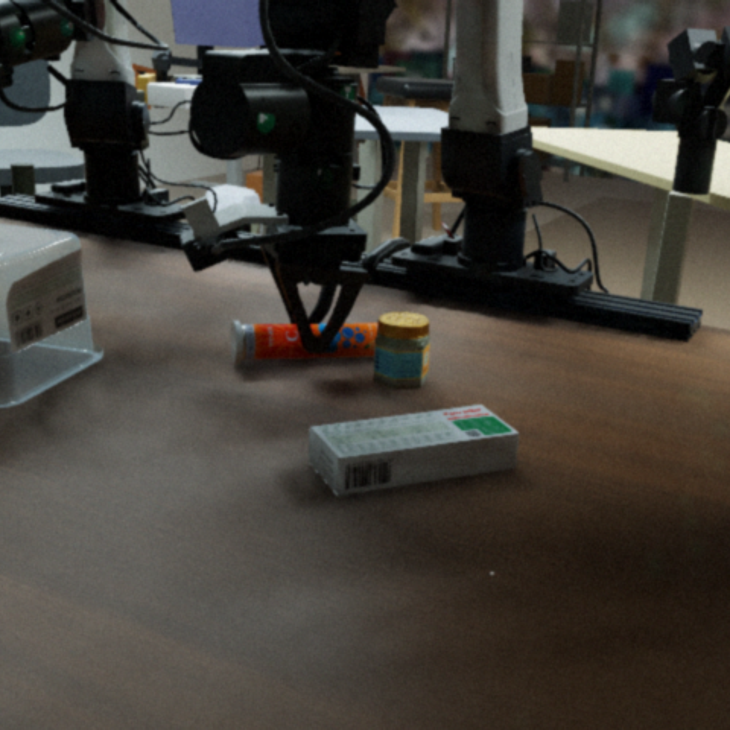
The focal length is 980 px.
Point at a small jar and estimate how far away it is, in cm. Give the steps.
Position in the image: (403, 371)
Opposite edges: (374, 359), (428, 363)
Apparent size = √((428 - 374)² + (363 - 359)²) = 54 px
True size ≈ 4.1 cm
Distance = focal length · true size / apparent size = 980 · 4.1 / 54 = 74.4 cm
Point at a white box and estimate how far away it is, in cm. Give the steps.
Position in the image: (495, 441)
Opposite edges: (308, 463), (518, 435)
Apparent size = √((518 - 308)² + (463 - 435)²) = 212 px
True size ≈ 13.1 cm
Distance = focal length · true size / apparent size = 980 · 13.1 / 212 = 60.6 cm
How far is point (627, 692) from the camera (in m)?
0.418
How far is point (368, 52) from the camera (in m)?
0.703
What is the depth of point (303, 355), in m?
0.785
